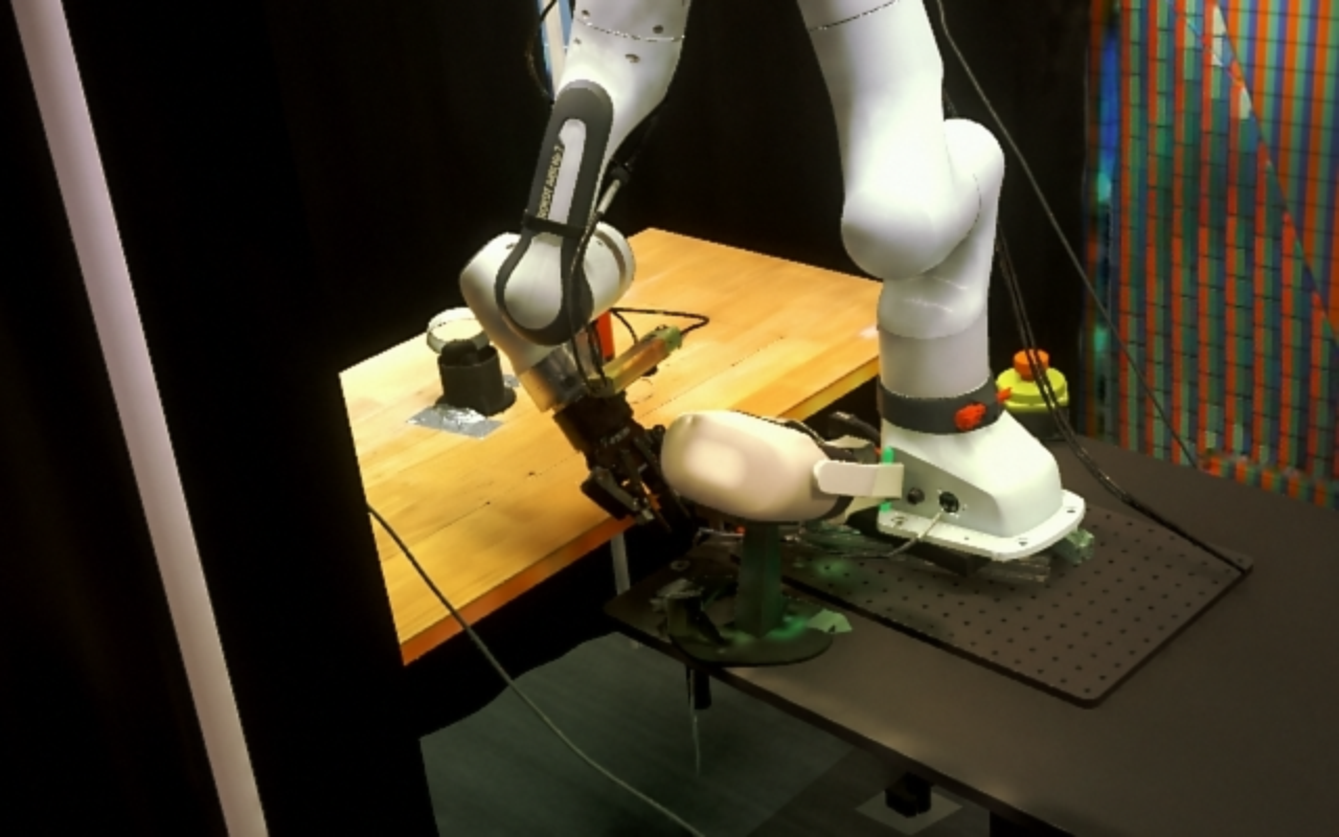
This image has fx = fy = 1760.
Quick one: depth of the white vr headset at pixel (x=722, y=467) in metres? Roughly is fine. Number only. 1.7
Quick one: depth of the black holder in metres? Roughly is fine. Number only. 2.2
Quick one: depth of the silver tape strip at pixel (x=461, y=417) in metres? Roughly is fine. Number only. 2.2
